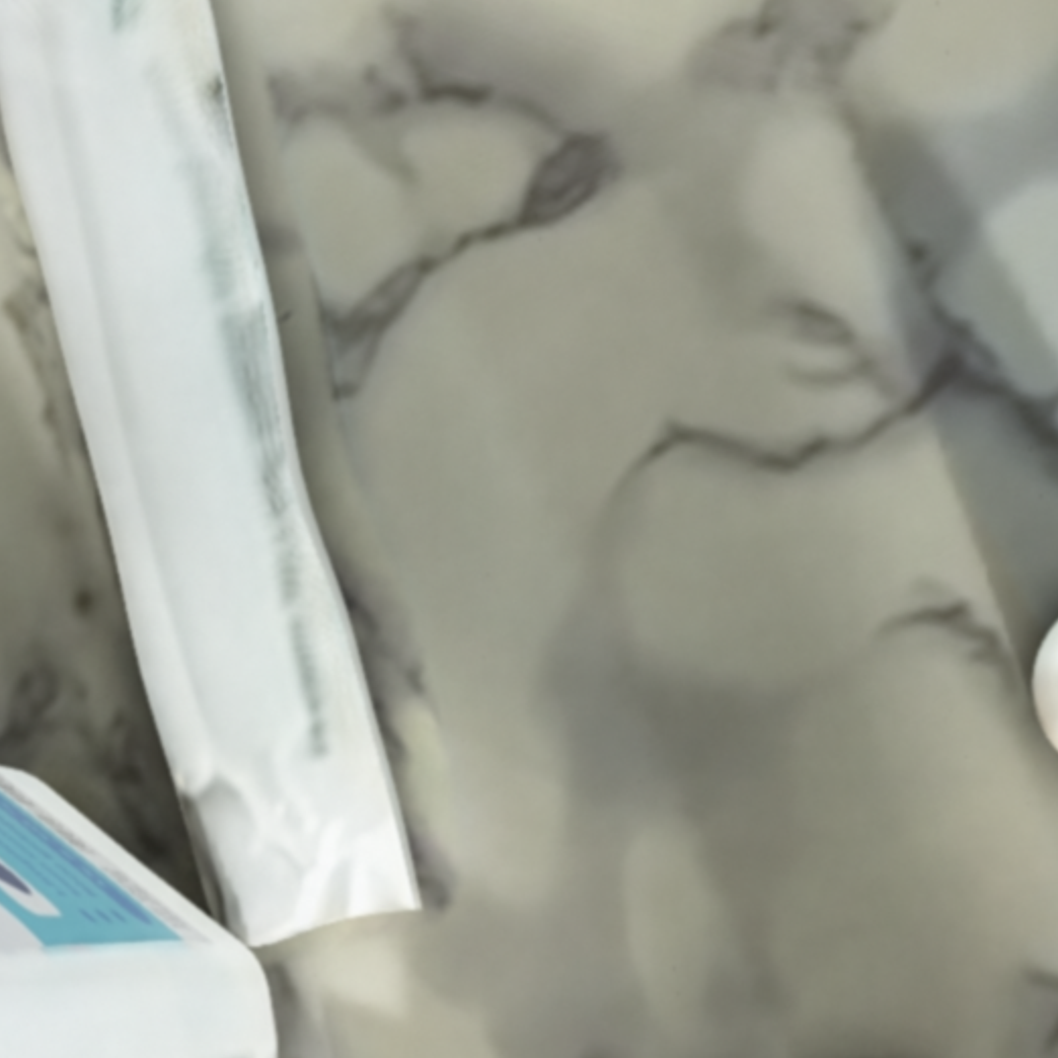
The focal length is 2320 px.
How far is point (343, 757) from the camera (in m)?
0.304
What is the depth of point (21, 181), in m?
0.319
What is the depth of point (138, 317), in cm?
31.0
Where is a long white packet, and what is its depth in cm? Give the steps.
Pixel: (244, 592)
Opposite edges: (87, 441), (287, 393)
Size in pixels = sqrt((287 - 87)^2 + (441 - 393)^2) = 206 px
Real size: about 2.7 cm
Depth = focal length * real size / size in pixels = 2320 * 2.7 / 206 = 30.4 cm
